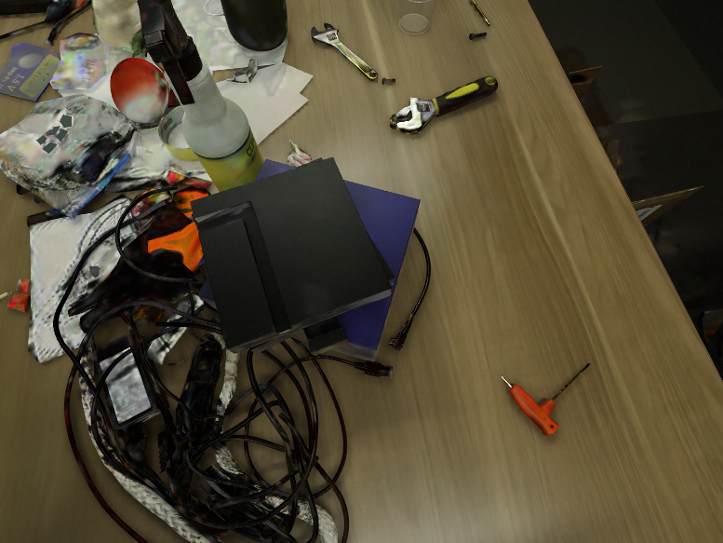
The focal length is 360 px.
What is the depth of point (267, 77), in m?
0.57
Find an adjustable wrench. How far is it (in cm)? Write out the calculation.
Position in the image: (463, 95)
Edge pixels: (390, 127), (490, 75)
Size in the image = sqrt((490 - 390)^2 + (127 - 75)^2) = 113 px
Actual size: about 17.5 cm
Distance from the camera = focal length * actual size / size in the image = 360 * 17.5 / 113 = 55.8 cm
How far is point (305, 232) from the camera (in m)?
0.34
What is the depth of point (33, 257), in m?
0.45
